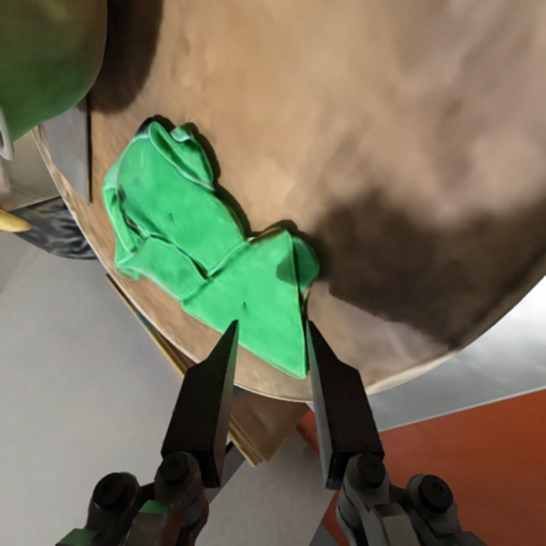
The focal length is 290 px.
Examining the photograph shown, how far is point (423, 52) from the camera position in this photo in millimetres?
85

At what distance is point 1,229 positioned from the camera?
1.311ft

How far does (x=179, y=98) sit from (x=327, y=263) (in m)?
0.117

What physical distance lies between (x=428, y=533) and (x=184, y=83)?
0.190 m

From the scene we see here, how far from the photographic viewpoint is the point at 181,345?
291 mm

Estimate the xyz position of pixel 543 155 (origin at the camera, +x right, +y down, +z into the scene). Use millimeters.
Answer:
(73, -32, 78)

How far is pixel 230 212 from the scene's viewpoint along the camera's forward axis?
15.6cm

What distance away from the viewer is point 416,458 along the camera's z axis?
4.553 feet

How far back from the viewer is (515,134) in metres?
0.080

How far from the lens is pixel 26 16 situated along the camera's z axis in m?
0.099

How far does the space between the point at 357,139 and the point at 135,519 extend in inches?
4.84

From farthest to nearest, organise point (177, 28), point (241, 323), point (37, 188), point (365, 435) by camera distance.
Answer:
point (37, 188), point (241, 323), point (177, 28), point (365, 435)

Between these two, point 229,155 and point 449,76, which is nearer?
point 449,76

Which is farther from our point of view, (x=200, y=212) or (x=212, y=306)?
(x=212, y=306)

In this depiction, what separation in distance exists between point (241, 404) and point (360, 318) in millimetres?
507

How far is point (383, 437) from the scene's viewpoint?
147.1cm

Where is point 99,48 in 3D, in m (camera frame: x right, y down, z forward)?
(-0.081, -0.105, 0.134)
